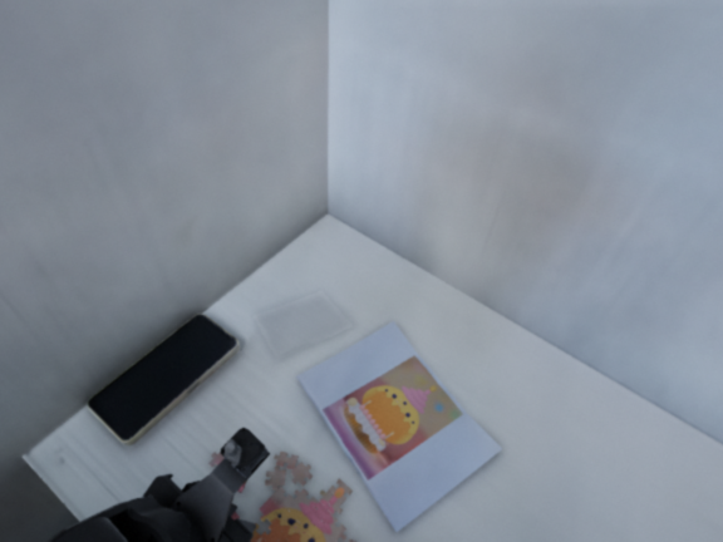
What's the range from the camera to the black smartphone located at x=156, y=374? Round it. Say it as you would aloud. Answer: Twenty-three inches
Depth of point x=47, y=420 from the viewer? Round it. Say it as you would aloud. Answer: Twenty-one inches
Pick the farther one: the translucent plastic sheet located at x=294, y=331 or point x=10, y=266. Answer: The translucent plastic sheet located at x=294, y=331
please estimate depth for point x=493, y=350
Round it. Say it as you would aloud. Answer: Twenty-five inches
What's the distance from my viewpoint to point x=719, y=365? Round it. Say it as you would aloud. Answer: Twenty inches
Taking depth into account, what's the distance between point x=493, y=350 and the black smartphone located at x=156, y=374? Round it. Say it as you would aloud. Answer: Seventeen inches
